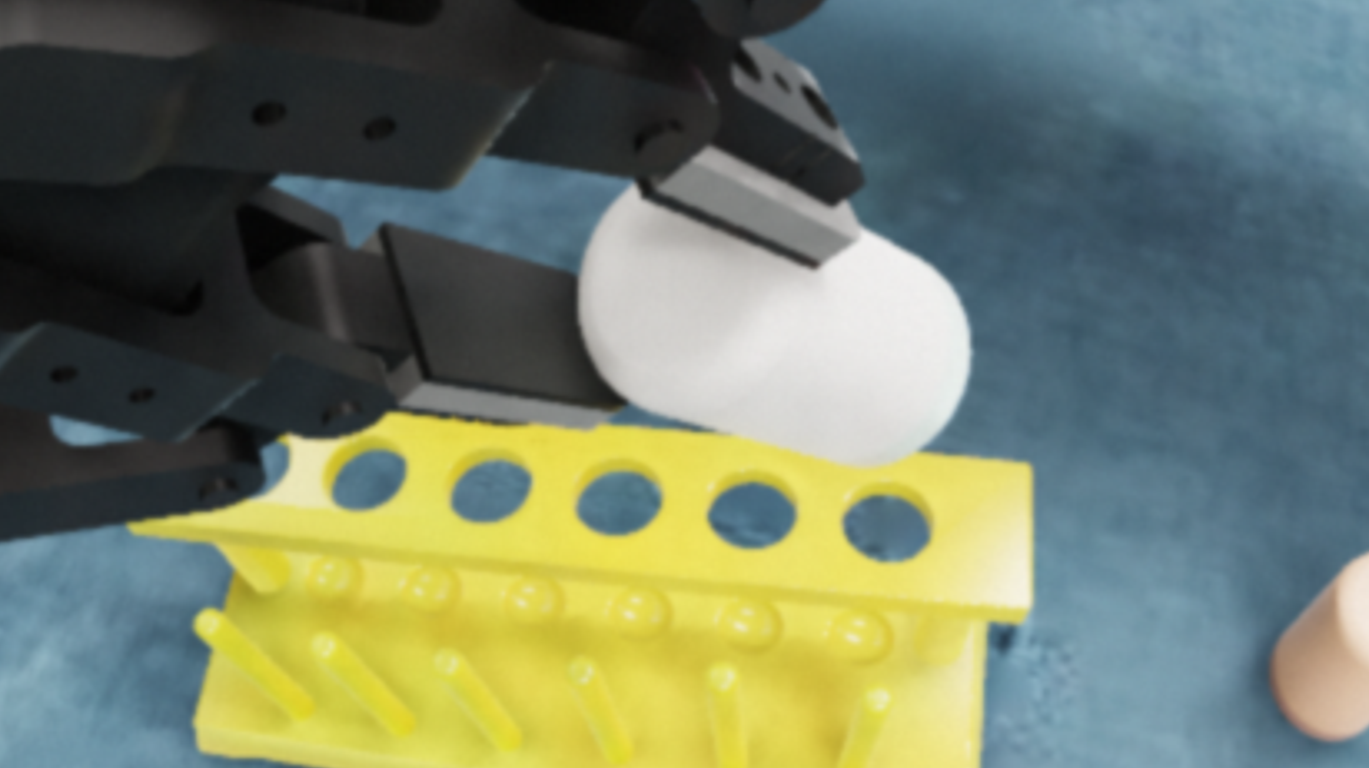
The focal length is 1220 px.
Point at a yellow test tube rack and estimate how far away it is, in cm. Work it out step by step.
Pixel: (745, 679)
Edge pixels: (232, 581), (986, 656)
Size in pixels = sqrt((986 - 232)^2 + (656 - 581)^2) = 758 px
Real size: about 22.6 cm
Depth = focal length * real size / size in pixels = 1220 * 22.6 / 758 = 36.4 cm
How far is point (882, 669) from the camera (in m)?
0.34
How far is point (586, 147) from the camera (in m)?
0.10
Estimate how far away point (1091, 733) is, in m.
0.35
